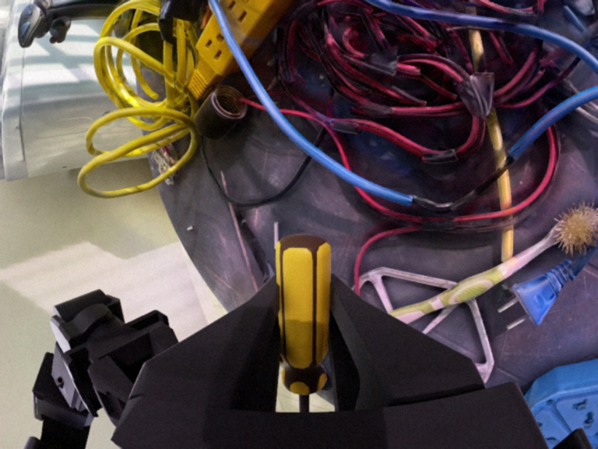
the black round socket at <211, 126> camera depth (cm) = 25.3
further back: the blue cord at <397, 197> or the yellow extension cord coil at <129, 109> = yellow extension cord coil
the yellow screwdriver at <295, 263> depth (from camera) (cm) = 9.3
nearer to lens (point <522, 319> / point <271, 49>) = point <522, 319>
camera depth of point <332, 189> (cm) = 23.0
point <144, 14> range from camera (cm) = 26.1
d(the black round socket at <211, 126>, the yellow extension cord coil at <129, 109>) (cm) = 8.0
